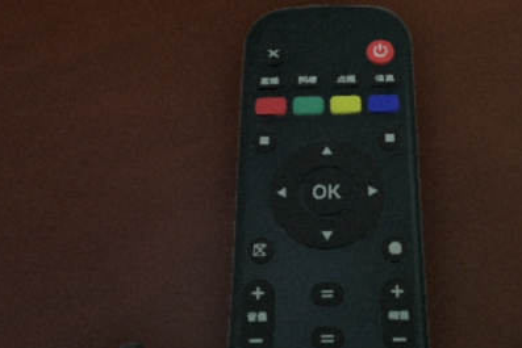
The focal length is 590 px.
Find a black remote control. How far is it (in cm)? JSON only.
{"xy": [330, 280], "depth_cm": 12.4}
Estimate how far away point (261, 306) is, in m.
0.121
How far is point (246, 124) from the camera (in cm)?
13.9
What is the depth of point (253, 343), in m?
0.118
